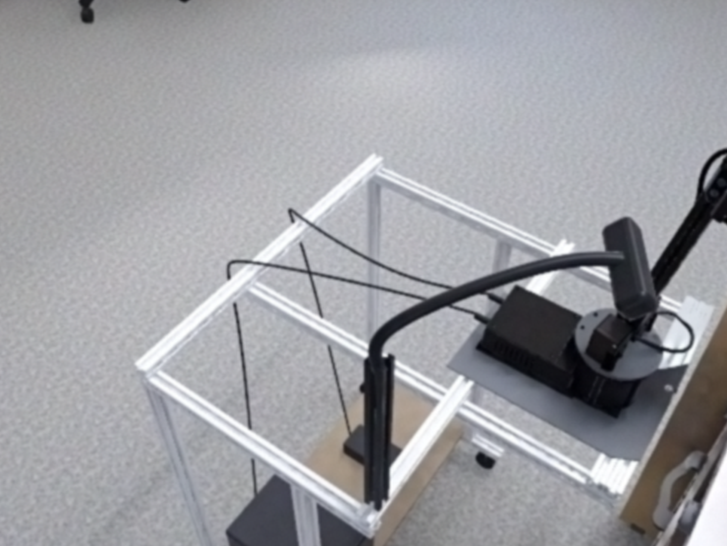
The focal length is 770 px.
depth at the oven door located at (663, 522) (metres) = 0.99
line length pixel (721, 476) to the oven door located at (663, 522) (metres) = 0.15
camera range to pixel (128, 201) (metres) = 2.20
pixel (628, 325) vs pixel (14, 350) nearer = pixel (628, 325)
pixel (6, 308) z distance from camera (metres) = 1.93
